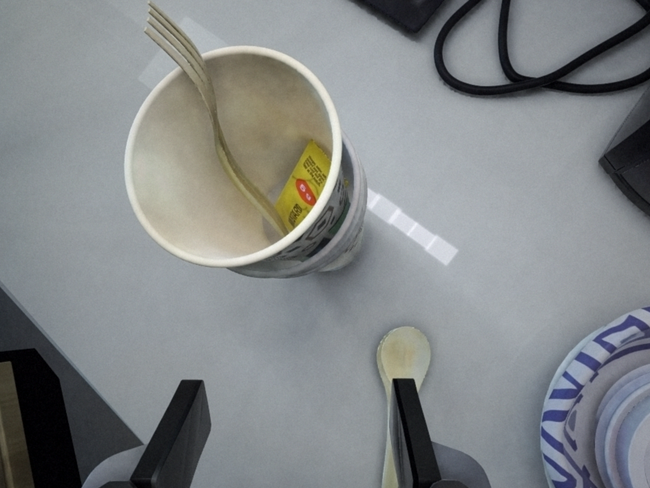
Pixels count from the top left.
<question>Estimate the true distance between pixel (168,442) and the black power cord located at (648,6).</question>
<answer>40cm.</answer>
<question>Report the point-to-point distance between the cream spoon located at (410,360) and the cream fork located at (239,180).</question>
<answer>18cm.</answer>
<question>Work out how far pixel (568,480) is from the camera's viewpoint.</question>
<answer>21cm.</answer>
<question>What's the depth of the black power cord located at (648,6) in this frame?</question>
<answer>29cm.</answer>
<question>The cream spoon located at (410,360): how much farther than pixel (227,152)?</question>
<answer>10cm.</answer>
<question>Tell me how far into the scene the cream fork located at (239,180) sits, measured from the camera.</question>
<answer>20cm.</answer>
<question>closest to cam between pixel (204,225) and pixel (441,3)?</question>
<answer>Pixel (204,225).</answer>
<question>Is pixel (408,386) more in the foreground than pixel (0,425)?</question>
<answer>Yes.</answer>
